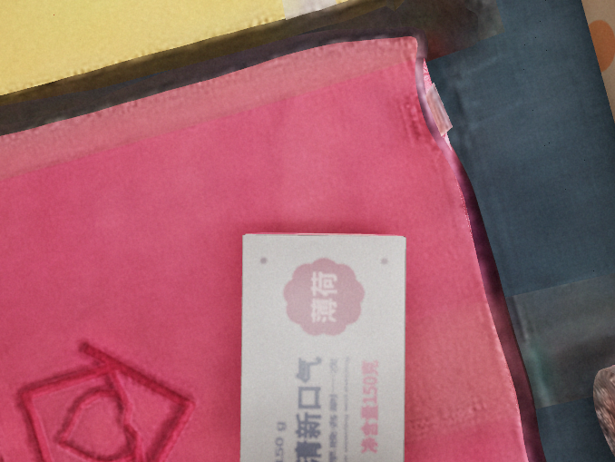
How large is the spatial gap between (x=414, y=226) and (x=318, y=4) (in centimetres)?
10.9

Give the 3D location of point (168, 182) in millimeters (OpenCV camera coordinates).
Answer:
(-62, -22, 222)

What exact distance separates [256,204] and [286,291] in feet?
0.189

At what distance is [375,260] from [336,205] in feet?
0.165

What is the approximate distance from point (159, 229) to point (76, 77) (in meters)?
0.078

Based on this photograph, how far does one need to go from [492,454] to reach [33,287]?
0.218 m

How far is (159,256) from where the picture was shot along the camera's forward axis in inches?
8.75

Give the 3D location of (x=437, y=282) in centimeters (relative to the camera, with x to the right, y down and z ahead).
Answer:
(5.9, 2.3, 21.3)

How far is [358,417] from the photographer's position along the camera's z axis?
0.569 feet

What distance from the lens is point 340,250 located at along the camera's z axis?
17.3 cm

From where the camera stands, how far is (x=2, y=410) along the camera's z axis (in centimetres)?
22.8

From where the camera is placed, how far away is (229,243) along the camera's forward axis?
22.0 cm

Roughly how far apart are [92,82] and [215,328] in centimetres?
12.4

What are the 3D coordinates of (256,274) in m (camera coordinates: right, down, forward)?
(-0.018, 0.015, 0.175)

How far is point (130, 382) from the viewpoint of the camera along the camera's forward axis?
22.4 centimetres

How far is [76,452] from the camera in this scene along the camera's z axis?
22.6cm

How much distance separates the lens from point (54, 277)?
0.226m

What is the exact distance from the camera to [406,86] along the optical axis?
0.699ft
